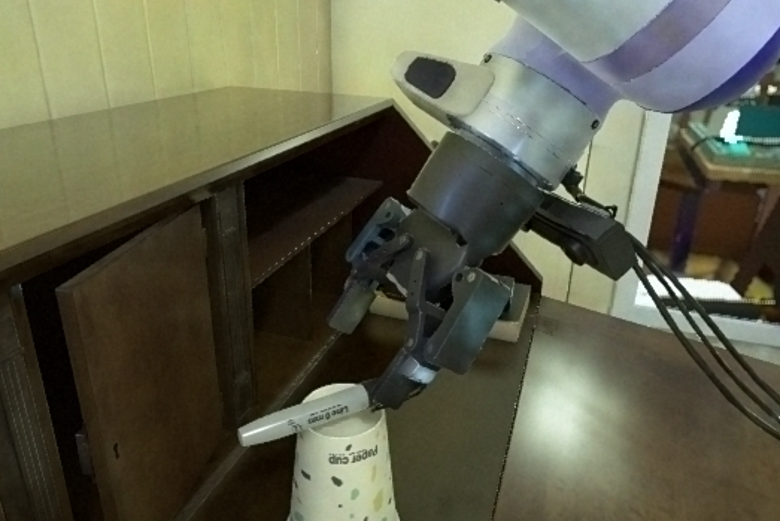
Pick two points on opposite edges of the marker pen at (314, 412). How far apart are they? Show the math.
Actual span ~ 8.6 cm
Opposite edges: (238, 438), (366, 395)
Span in pixels = sqrt((366 - 238)**2 + (438 - 395)**2) = 135 px
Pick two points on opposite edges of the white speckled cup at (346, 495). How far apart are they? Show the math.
Actual span ~ 7.4 cm
Opposite edges: (290, 503), (393, 489)
Span in pixels = sqrt((393 - 290)**2 + (503 - 489)**2) = 104 px
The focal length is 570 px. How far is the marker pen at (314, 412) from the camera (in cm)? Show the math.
Distance from the camera = focal length * actual span / span in pixels = 570 * 8.6 / 135 = 36.3 cm
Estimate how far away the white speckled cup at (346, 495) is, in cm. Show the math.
Distance from the camera = focal length * actual span / span in pixels = 570 * 7.4 / 104 = 40.6 cm
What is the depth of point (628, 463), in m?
0.528
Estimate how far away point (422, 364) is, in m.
0.334
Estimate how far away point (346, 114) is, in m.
0.668
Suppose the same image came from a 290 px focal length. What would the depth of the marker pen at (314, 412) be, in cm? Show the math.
Distance from the camera = focal length * actual span / span in pixels = 290 * 8.6 / 135 = 18.5 cm
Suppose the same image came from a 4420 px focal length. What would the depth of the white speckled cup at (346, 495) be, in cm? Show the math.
Distance from the camera = focal length * actual span / span in pixels = 4420 * 7.4 / 104 = 314.5 cm
